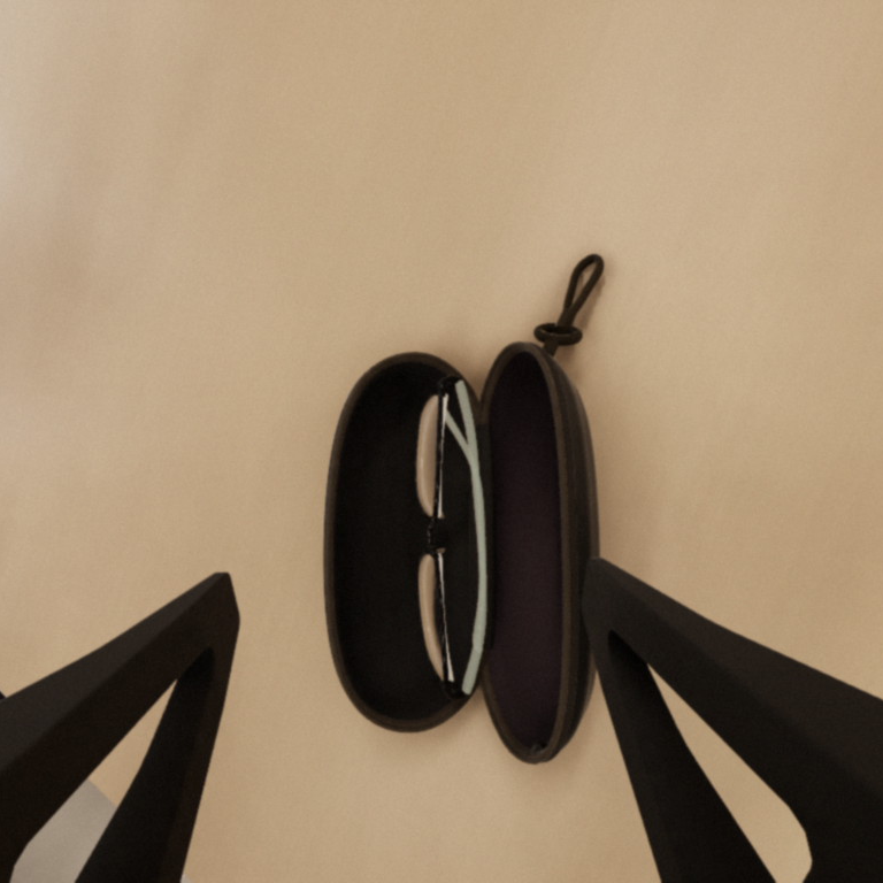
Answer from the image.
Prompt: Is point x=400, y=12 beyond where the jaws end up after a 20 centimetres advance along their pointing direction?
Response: Yes.

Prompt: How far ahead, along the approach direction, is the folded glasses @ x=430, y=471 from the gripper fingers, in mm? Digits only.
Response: 114

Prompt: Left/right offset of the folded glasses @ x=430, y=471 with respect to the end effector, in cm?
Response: right: 1.0

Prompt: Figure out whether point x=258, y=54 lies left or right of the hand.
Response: left

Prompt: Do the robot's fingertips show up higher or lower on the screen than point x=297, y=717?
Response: Higher.

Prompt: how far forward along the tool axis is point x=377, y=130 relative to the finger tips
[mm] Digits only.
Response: 255

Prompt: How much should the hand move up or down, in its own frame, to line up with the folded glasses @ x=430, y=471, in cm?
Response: down: 3.7

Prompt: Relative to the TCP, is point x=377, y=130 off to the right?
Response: No.

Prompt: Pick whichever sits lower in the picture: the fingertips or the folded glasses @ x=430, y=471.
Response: The fingertips.

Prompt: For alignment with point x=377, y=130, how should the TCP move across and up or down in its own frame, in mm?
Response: left: 14, up: 102

